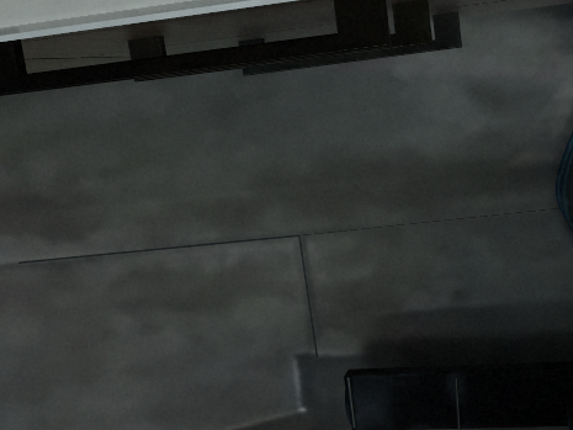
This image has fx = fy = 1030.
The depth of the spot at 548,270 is 1.24m.
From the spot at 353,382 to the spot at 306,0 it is 0.72m.
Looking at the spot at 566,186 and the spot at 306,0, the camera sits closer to the spot at 306,0.
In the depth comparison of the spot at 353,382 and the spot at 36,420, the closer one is the spot at 353,382.
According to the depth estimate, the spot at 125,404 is 1.40m from the camera.
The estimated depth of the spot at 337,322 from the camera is 1.31m.
